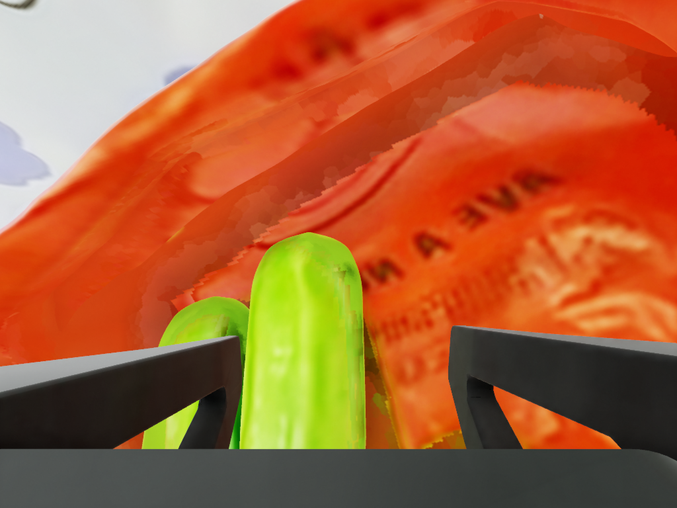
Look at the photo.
Q: the move, not forward, that aims the claw at the spot at (317, 226) in inches? Count right and down as positive.
A: (-0.5, -0.5)
Q: can u tell if the green elongated vegetable at pixel (309, 327) is left or right of gripper
A: left
Q: How far is the spot at (381, 134) from the end of the gripper fingers in inches?
A: 4.5
Q: what correction lines the end effector up with the spot at (326, 22)? horizontal and vertical
Give it in inches. Use signs: + is right and down.
A: (-0.2, -3.1)
Q: Question for the scene: gripper goes 0.8 inches ahead in its facing direction — is the green elongated vegetable at pixel (309, 327) still beyond it? Return a boolean.
A: True
